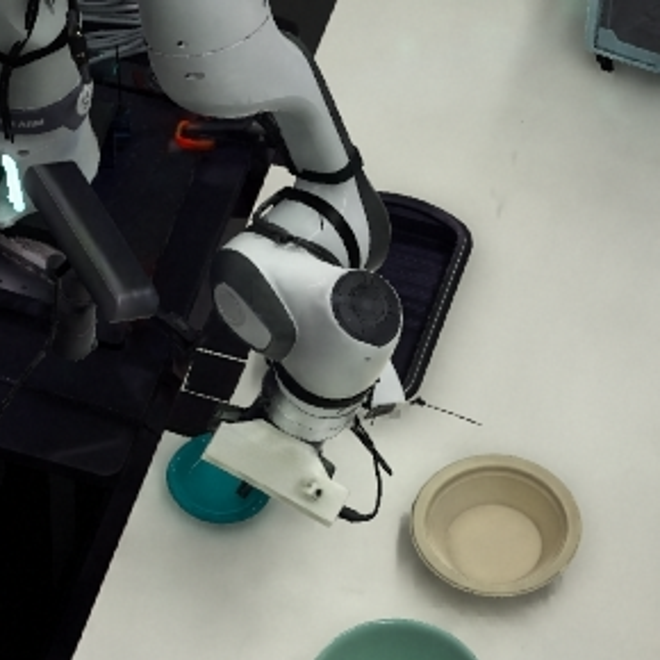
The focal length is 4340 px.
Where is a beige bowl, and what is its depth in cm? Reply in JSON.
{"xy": [501, 499], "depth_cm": 407.2}
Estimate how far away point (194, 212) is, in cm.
433.4
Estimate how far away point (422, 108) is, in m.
4.350
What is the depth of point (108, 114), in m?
4.332
